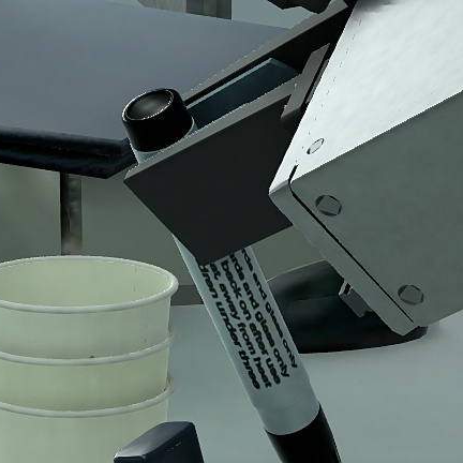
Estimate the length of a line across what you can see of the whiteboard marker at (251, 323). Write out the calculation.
True size ≈ 1.6 cm
Edges: (220, 338), (279, 311)
Apparent size = √((279 - 220)² + (338 - 311)²) = 65 px
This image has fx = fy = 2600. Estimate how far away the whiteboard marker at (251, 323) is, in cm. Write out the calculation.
Depth = focal length · true size / apparent size = 2600 · 1.6 / 65 = 64.0 cm
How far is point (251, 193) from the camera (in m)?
0.612
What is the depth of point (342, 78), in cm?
54.9
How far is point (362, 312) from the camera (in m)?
0.545
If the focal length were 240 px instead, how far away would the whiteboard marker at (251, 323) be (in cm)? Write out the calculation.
Depth = focal length · true size / apparent size = 240 · 1.6 / 65 = 5.9 cm
